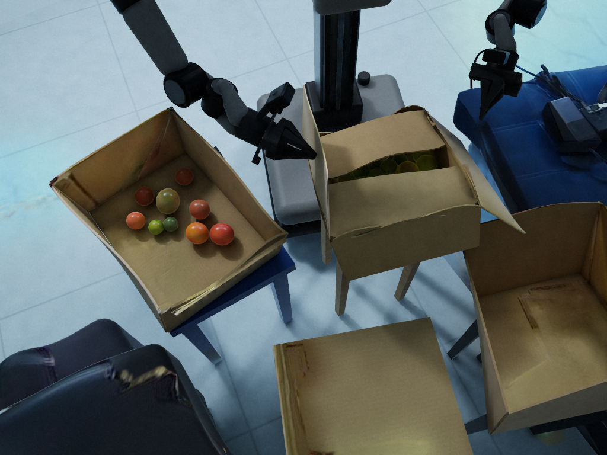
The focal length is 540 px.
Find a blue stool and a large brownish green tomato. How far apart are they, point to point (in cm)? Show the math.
Blue stool: pixel (265, 274), depth ≈ 116.5 cm
Large brownish green tomato: pixel (169, 204), depth ≈ 118.6 cm
Gap in the image plane ≈ 26.2 cm
Depth gap = 118.6 − 116.5 = 2.1 cm
Straight-line distance = √(gap in the image plane² + depth gap²) = √(26.2² + 2.1²) = 26.3 cm
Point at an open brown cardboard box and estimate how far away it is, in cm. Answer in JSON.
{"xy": [408, 234], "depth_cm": 95.7}
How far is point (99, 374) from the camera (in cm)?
101.8
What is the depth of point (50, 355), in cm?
111.9
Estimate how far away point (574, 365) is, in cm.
108.6
